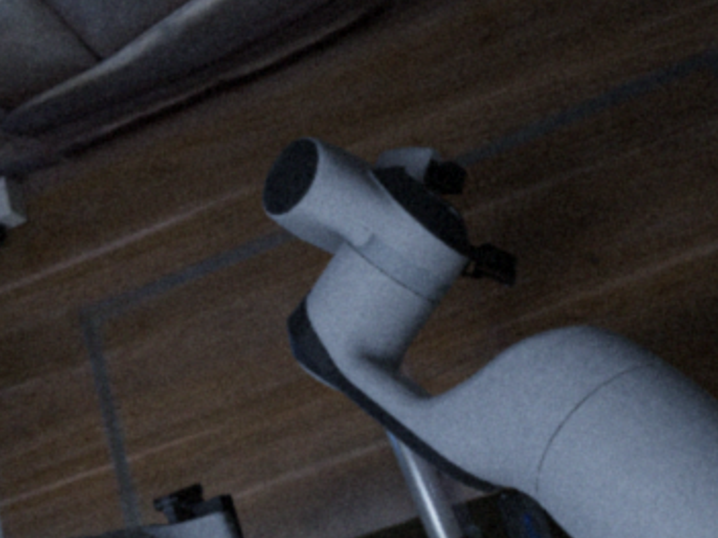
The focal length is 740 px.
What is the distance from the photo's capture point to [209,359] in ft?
3.752

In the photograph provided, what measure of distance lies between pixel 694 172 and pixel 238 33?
0.677 meters

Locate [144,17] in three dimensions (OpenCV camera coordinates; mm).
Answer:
(-282, -329, 1020)

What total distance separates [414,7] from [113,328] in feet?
2.326

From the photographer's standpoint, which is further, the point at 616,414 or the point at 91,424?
the point at 91,424

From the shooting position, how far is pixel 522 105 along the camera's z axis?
1.137 meters

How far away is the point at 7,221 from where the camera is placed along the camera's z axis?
4.129 ft

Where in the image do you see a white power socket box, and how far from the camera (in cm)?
[3, 213], 123.9 cm

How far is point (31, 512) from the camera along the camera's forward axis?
114.3cm

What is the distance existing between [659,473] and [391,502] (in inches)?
28.64

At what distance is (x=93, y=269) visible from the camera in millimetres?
1231

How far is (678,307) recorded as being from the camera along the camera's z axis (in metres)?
1.009

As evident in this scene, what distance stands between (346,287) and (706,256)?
65.1 cm

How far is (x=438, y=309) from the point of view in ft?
3.554

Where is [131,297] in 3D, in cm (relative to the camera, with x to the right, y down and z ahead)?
(-36.3, 4.8, 120.1)

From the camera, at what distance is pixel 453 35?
119.4 cm

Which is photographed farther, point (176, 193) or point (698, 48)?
point (176, 193)
